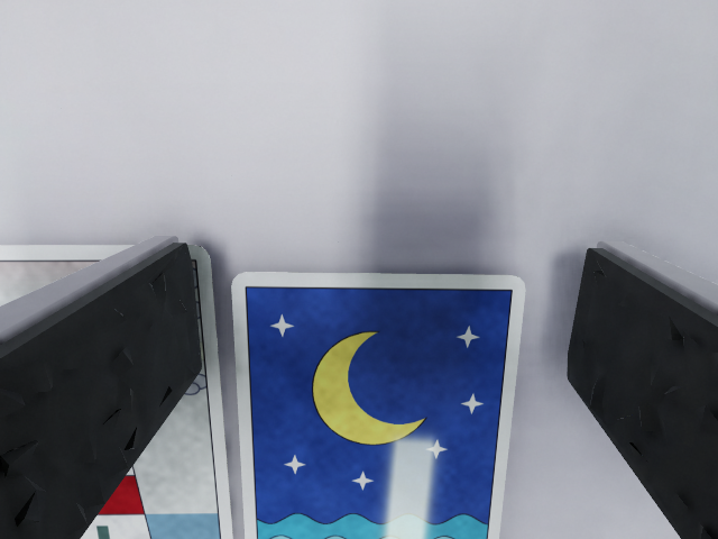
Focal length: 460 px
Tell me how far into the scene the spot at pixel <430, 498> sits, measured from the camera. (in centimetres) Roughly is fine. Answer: 10 centimetres
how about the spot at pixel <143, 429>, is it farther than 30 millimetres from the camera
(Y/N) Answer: Y
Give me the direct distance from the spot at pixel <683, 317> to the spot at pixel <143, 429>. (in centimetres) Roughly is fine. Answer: 7 centimetres
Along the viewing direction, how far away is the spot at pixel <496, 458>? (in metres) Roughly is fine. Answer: 0.10 metres
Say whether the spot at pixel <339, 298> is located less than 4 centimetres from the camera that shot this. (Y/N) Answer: N
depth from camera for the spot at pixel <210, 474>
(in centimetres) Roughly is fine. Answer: 10 centimetres
